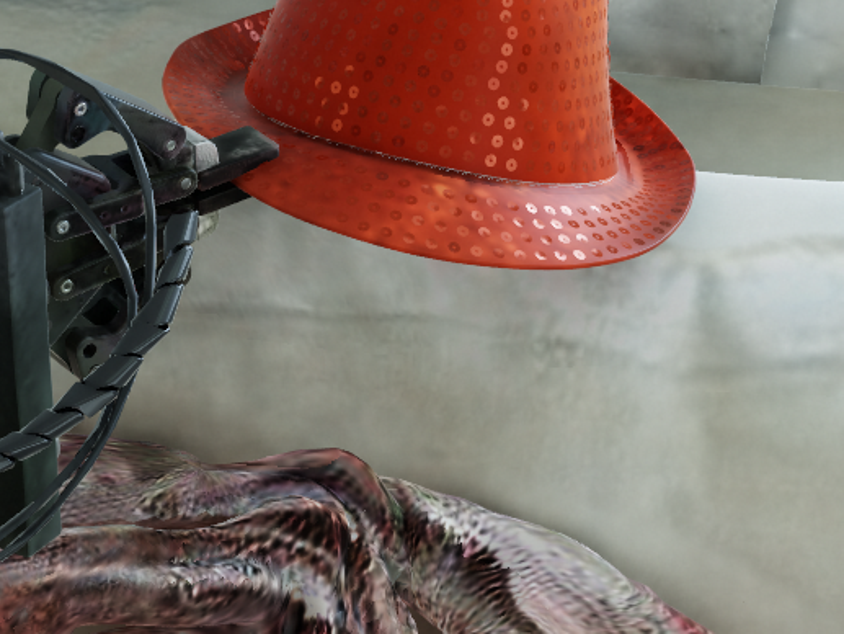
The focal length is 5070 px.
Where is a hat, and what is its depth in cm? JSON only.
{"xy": [454, 93], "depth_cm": 190.0}
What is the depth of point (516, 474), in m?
1.964
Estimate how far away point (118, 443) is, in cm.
198.4
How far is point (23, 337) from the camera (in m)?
1.749
